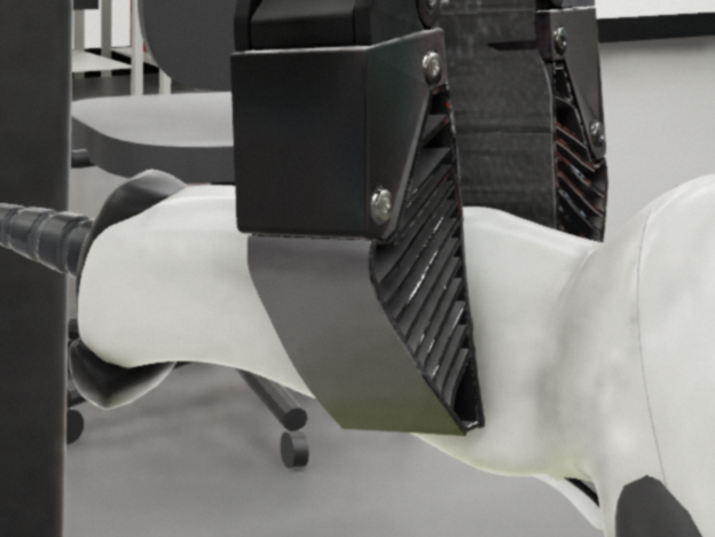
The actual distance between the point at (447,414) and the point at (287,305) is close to 1.3 in.
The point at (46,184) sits 38.1 in from the camera.
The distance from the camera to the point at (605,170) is 15.2 in.
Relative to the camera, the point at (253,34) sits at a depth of 12.5 in.
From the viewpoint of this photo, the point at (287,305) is 12.8 in away.
